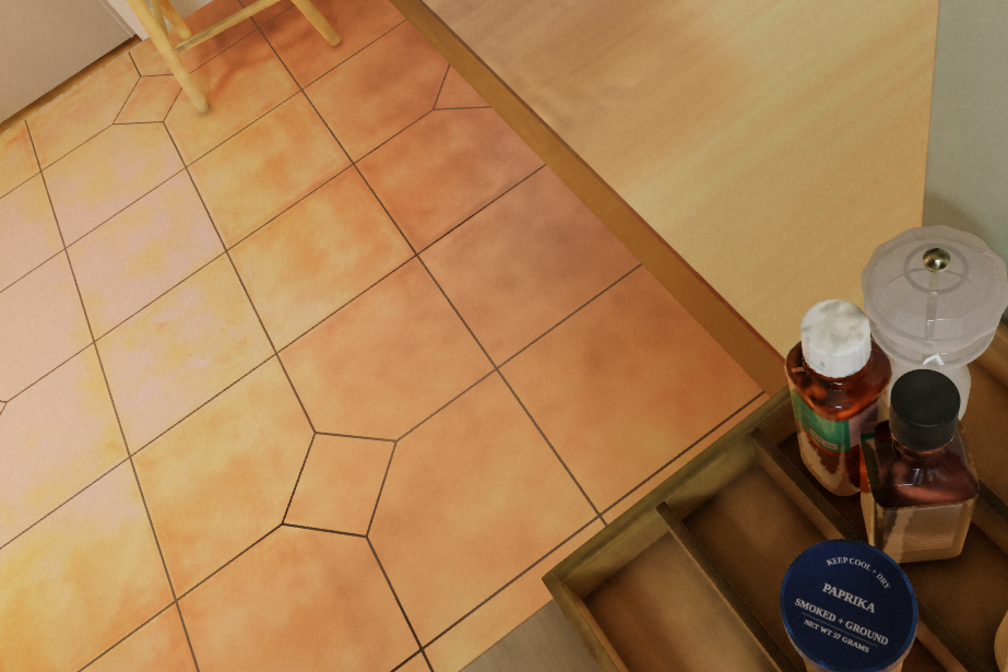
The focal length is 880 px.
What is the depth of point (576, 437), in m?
1.569
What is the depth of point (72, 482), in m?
1.846
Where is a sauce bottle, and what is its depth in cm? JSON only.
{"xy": [906, 516], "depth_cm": 38.3}
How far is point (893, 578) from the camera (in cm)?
34.2
